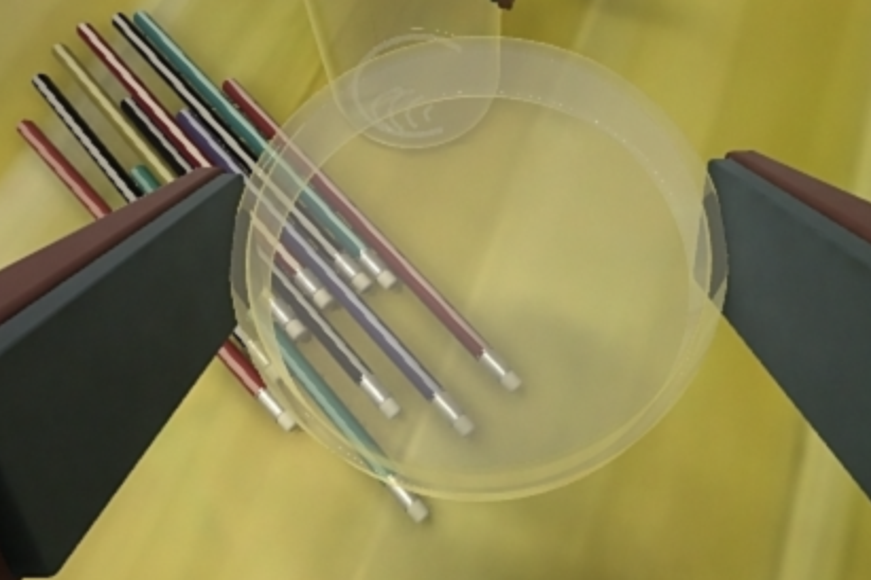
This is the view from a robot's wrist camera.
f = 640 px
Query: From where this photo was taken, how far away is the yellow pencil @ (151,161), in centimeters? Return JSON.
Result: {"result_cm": 26.1}
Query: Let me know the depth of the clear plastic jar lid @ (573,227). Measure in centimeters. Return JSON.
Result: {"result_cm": 9.1}
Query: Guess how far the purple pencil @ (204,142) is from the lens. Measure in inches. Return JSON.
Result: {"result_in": 10.4}
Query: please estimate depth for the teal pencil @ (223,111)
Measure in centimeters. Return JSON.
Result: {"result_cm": 27.1}
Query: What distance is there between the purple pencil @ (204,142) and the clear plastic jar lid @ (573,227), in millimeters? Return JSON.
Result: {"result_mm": 220}
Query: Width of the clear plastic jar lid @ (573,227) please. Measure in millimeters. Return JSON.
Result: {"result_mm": 69}
